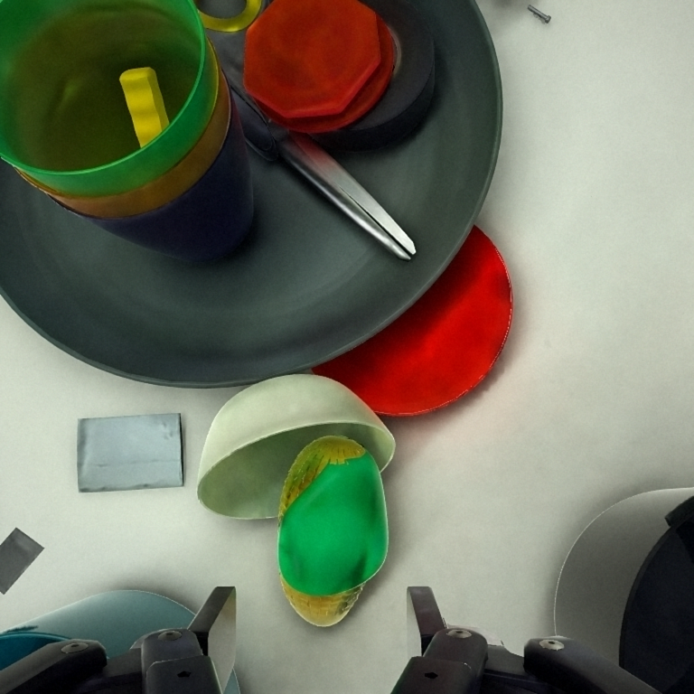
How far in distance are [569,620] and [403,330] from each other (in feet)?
0.444

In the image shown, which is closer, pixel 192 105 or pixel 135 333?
pixel 192 105

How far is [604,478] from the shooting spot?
27.3cm

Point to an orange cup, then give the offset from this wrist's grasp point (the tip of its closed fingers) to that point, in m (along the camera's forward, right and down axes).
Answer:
(169, 179), offset (0.015, -0.050, -0.134)

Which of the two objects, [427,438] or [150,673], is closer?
[150,673]

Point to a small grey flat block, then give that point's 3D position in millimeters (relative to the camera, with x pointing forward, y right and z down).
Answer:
[137,440], at (291, -100, 45)

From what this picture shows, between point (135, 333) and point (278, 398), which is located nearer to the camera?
point (278, 398)

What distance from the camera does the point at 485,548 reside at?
0.272 metres

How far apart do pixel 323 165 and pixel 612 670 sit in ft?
0.758

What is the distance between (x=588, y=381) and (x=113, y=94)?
23.8cm

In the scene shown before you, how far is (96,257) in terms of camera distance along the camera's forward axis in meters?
0.296

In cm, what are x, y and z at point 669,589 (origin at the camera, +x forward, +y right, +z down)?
(25.7, 13.6, 10.3)

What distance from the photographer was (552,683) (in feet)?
0.392

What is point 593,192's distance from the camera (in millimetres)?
294

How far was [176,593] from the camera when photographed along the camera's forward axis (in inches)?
11.04

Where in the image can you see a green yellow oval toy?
(332, 511)

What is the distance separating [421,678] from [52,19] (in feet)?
0.752

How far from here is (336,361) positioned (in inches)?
11.04

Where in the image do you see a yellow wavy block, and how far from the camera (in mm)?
(154, 123), 233 mm

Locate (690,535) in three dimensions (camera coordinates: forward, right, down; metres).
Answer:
(0.262, 0.148, 0.081)

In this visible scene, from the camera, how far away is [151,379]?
24.8 centimetres
